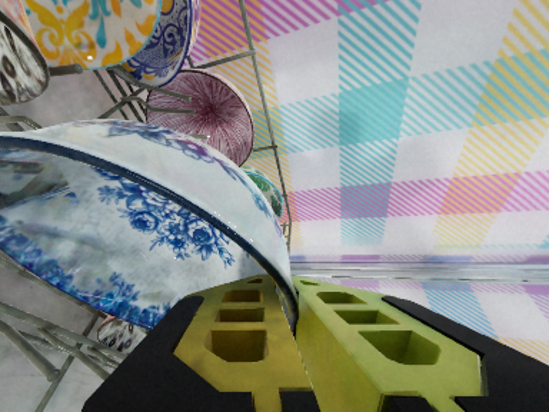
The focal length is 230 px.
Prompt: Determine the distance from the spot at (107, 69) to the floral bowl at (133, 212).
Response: 16.1 cm

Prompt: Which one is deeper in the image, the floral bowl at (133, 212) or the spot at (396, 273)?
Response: The spot at (396, 273) is more distant.

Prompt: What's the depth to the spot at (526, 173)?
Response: Roughly 41.0 cm from the viewpoint.

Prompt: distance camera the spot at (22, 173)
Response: Estimated at 6.2 cm.

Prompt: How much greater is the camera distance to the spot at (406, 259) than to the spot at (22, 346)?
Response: Depth difference is 49.9 cm.

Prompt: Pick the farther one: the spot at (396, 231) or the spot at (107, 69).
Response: My answer is the spot at (396, 231).

